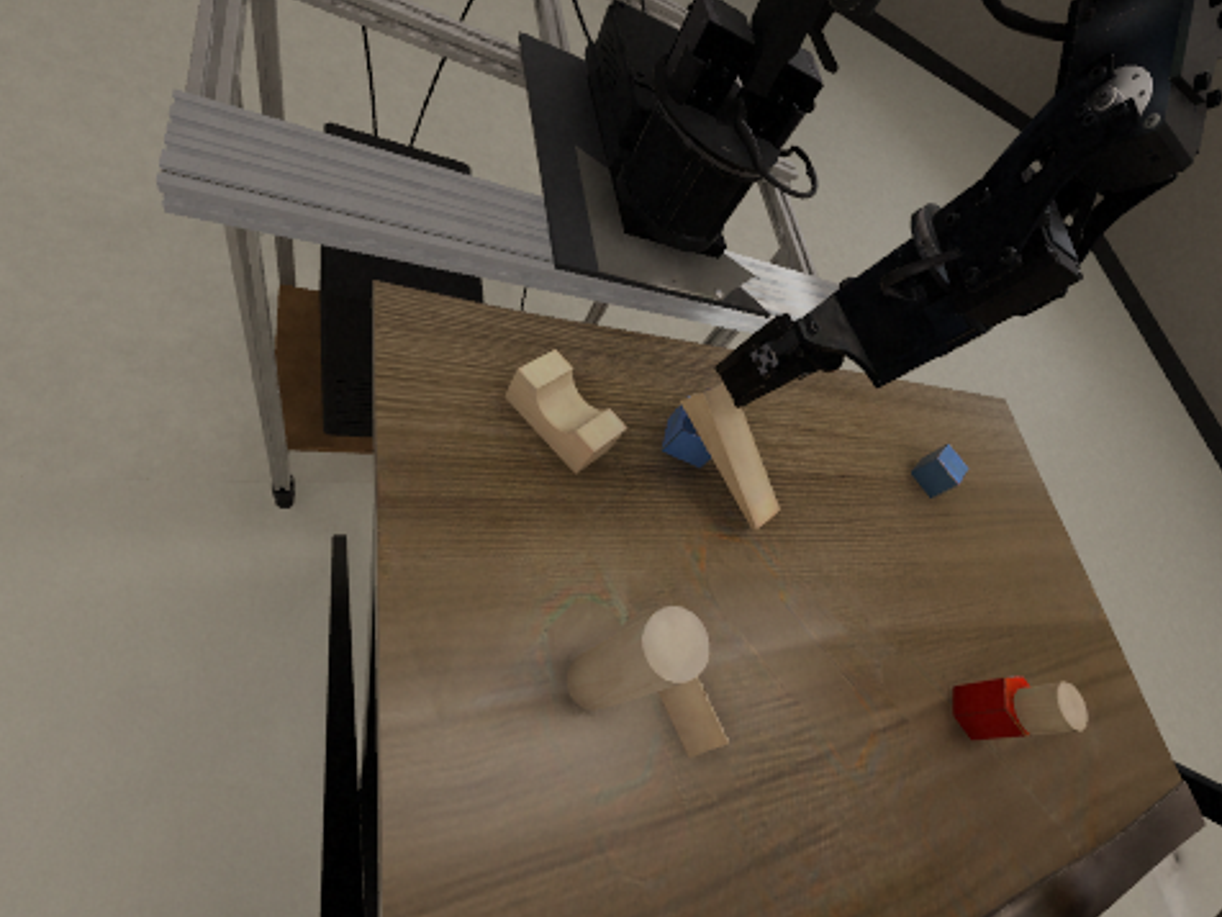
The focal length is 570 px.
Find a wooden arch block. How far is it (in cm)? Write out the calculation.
Position in the image: (540, 396)
Endpoints: (524, 366), (603, 452)
Apparent size = √((603 − 524)² + (452 − 366)²) = 117 px
True size ≈ 6.3 cm
Depth = focal length × true size / apparent size = 570 × 6.3 / 117 = 30.7 cm
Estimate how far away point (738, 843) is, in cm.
29.1
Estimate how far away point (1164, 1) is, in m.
0.16
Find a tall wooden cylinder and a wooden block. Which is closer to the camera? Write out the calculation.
Tall wooden cylinder: at (650, 669), depth ≈ 21.1 cm
Wooden block: at (717, 414), depth ≈ 34.0 cm
Comparison: 21.1 < 34.0
Closer to the camera: tall wooden cylinder
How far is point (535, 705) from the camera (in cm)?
27.0
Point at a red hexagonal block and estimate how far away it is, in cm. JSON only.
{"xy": [994, 717], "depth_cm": 37.9}
